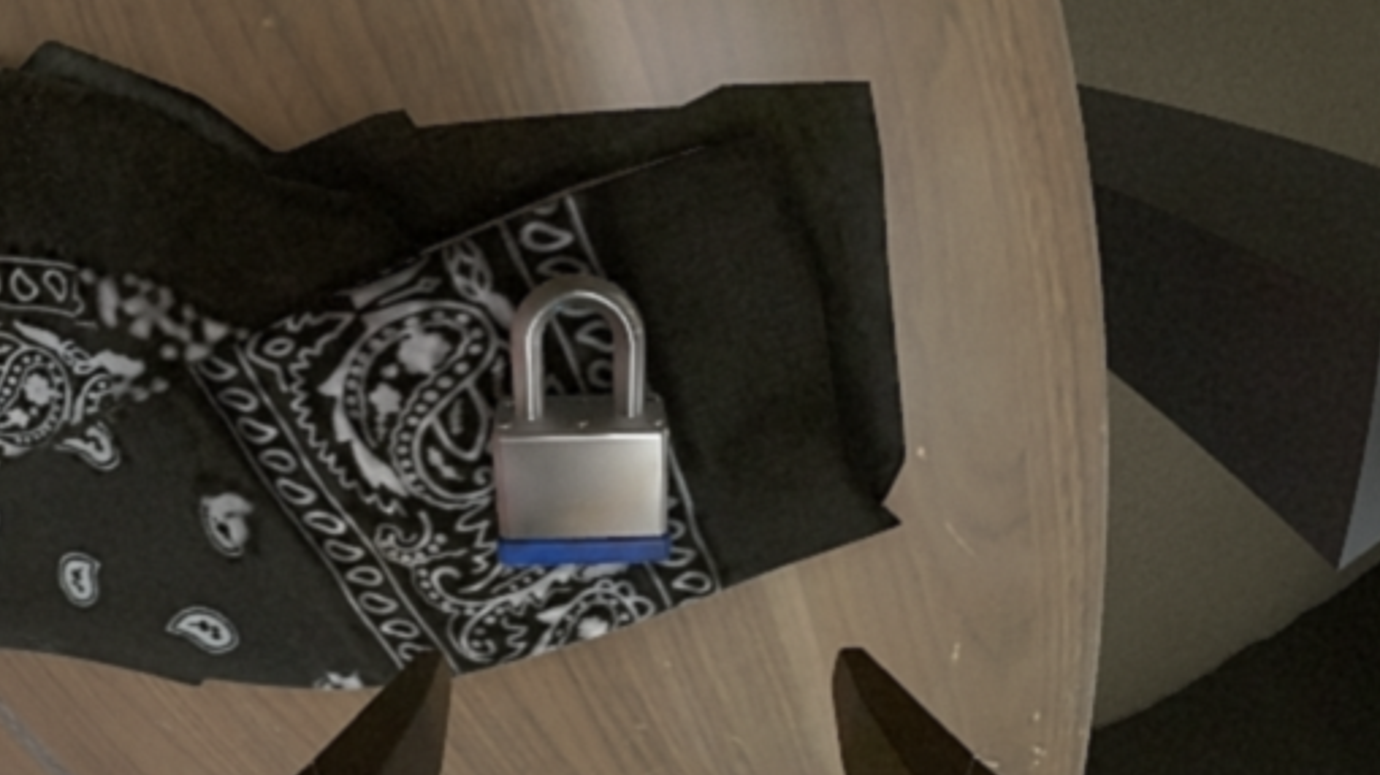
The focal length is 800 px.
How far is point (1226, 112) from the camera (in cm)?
105.1
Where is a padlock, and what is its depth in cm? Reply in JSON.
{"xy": [597, 508], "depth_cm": 18.2}
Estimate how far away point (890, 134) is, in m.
0.184
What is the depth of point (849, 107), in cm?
18.0
